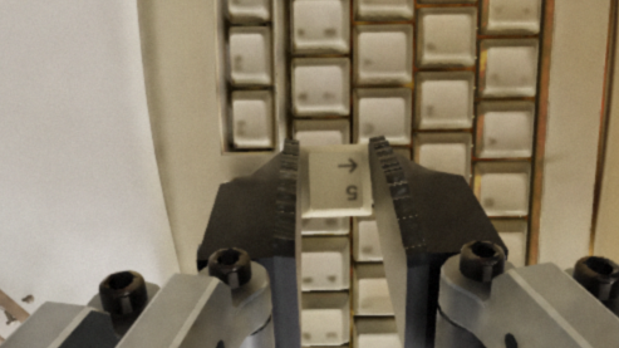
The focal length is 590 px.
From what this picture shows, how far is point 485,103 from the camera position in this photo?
0.182 m

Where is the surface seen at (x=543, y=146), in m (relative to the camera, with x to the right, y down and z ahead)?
(0.072, -0.008, 0.182)

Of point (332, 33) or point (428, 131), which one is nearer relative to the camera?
point (332, 33)

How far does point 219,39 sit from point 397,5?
0.056m

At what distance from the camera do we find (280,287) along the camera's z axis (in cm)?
8.4

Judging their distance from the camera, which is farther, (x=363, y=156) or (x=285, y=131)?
(x=285, y=131)

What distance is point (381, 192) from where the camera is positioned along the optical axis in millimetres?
111

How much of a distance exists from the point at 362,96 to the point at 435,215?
0.090 metres

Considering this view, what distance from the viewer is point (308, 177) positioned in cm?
13.0

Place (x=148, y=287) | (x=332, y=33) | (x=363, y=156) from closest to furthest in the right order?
1. (x=148, y=287)
2. (x=363, y=156)
3. (x=332, y=33)

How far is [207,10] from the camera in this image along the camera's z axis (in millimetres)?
176

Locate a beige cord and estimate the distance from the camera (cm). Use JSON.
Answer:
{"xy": [13, 310], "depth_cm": 19.2}

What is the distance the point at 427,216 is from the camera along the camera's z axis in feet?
0.301

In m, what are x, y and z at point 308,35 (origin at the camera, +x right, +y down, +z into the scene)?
(0.000, -0.040, 0.171)

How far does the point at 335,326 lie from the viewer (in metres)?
0.187

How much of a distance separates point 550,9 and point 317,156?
9.4 cm

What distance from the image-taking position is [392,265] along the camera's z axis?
0.323 ft

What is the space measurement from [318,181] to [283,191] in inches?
1.37
